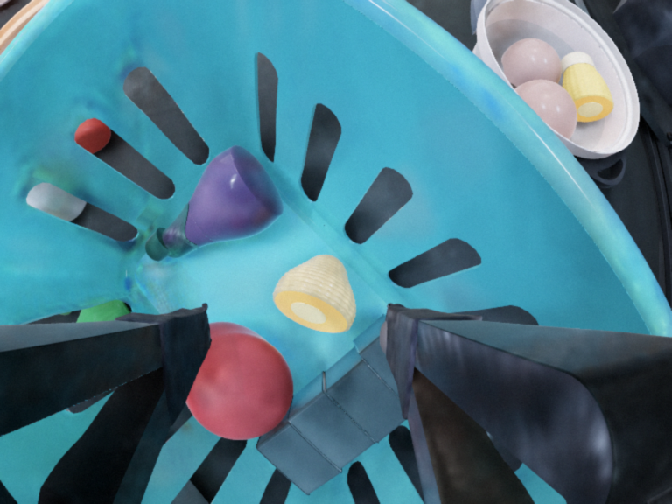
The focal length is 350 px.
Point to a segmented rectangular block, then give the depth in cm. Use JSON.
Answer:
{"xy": [325, 428], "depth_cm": 14.3}

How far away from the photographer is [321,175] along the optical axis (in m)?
0.192

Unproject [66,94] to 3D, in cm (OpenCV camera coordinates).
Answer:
(-9.5, -5.6, 8.8)

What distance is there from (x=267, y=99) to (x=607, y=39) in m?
0.230

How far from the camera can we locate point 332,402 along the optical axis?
144mm

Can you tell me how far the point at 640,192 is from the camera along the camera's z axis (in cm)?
20.1

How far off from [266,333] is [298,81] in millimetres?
129

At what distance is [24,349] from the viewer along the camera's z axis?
2.9 cm

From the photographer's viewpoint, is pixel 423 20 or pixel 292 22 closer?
pixel 423 20

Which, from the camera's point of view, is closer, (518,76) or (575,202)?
(575,202)

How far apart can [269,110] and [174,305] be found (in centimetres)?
12.7

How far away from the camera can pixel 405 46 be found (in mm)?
64

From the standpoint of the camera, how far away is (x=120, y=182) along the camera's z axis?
0.141m

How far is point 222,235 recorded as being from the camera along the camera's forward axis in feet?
0.520

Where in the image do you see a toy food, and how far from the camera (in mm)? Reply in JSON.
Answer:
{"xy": [319, 297], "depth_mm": 146}

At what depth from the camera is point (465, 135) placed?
0.237 feet

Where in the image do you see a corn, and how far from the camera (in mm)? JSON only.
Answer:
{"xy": [582, 73], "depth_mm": 157}

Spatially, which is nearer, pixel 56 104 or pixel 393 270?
pixel 56 104

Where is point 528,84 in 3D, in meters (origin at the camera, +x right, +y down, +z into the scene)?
(0.112, -0.098, 0.164)

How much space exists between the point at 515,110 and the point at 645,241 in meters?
0.251
